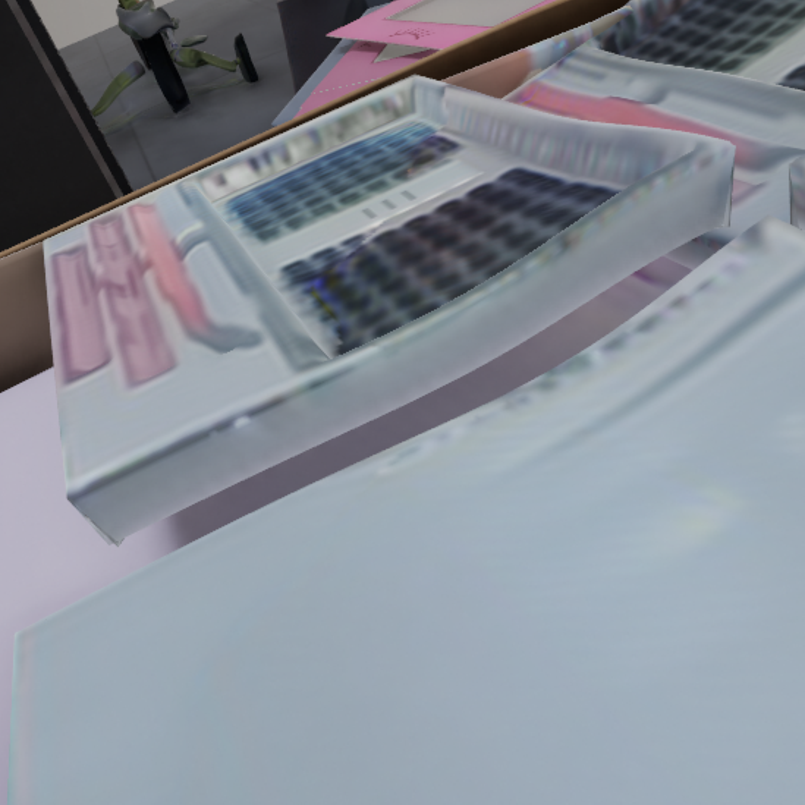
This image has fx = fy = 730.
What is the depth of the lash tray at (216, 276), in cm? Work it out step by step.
True span ≈ 14.7 cm
Edges: (57, 405), (626, 124)
Span in the image = √((626 − 57)² + (405 − 124)²) = 635 px
Distance = focal length × true span / span in the image = 730 × 14.7 / 635 = 16.9 cm
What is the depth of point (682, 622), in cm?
9.6
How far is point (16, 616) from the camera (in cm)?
17.3
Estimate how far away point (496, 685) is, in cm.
9.8
